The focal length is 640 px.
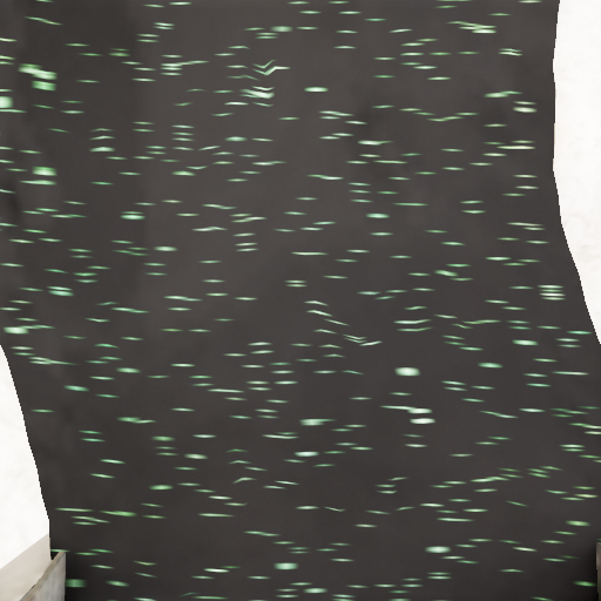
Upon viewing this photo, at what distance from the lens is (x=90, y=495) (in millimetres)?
72

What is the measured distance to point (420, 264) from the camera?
7.4cm

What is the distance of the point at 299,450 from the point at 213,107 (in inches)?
1.64

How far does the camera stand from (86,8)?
7.7 cm

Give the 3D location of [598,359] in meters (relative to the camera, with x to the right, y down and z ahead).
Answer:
(0.034, 0.007, 0.072)

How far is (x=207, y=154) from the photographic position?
7.6cm

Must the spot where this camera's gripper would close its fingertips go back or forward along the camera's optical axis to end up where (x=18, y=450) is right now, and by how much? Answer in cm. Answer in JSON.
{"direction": "forward", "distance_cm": 2.1}

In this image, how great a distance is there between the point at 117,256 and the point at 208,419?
22mm

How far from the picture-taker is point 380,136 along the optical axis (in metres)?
0.076

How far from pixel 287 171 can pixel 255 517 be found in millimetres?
40

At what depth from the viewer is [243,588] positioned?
0.239 ft

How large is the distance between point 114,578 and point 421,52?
0.070m

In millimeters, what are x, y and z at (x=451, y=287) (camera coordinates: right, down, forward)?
(17, -2, 73)

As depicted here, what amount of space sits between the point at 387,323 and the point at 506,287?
0.046 feet

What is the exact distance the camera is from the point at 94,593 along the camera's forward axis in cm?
7.2

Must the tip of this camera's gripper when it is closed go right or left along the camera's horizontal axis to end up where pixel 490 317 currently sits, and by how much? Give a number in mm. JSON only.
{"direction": "right", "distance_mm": 18}

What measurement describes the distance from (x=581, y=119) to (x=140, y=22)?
7.8cm

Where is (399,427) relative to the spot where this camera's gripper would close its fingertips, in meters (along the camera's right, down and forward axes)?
(0.008, -0.018, -0.020)

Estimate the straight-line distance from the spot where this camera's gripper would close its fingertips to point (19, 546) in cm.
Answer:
5.9

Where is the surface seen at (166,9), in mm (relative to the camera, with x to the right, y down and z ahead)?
(-16, -35, 78)

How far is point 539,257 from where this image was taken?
73 mm

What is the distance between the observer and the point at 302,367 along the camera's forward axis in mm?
73
